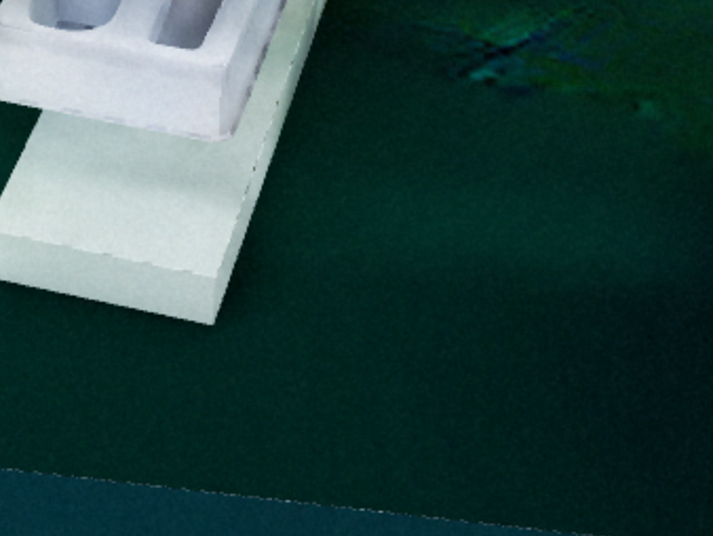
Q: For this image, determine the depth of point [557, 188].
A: 94.6cm
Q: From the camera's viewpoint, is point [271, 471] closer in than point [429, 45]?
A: yes
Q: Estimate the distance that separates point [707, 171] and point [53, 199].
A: 33.1cm
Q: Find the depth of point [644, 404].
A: 85.1cm
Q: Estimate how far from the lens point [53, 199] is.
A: 85.9cm
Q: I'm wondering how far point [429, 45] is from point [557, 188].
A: 12.3cm
